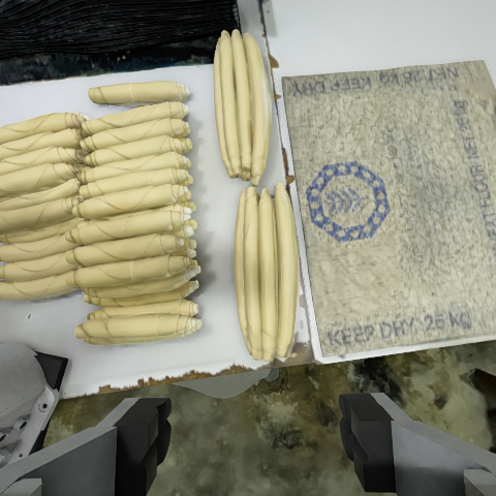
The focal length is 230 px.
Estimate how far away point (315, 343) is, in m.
0.415
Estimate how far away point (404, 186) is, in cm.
44.8
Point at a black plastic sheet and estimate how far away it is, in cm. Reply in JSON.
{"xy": [45, 69], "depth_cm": 46.9}
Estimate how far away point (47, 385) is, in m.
0.378
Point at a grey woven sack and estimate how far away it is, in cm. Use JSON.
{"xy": [370, 200], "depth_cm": 44.3}
